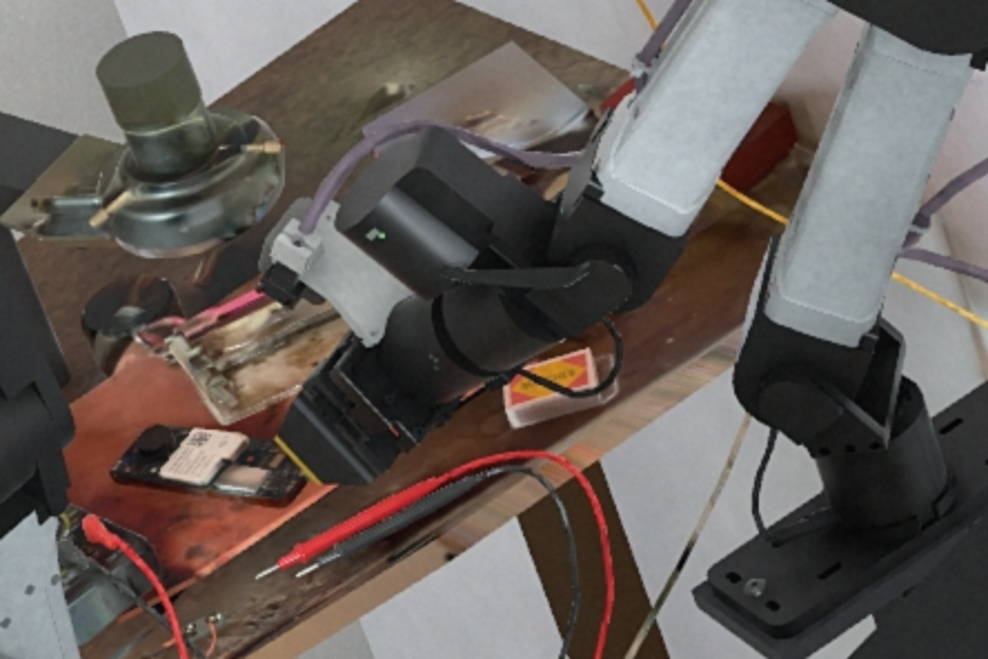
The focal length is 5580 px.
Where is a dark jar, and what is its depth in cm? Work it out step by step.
Position in the image: (139, 323)
Edge pixels: (89, 344), (173, 286)
Size in the image = sqrt((173 - 89)^2 + (344 - 286)^2) = 102 px
Real size ≈ 5.8 cm
Depth = focal length * real size / size in the image = 5580 * 5.8 / 102 = 317.3 cm
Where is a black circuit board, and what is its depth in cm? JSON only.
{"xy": [210, 459], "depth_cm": 303.1}
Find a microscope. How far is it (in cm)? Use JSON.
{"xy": [188, 159], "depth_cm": 294.4}
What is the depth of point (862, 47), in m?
2.654
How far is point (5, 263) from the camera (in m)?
3.131
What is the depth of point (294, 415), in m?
2.875
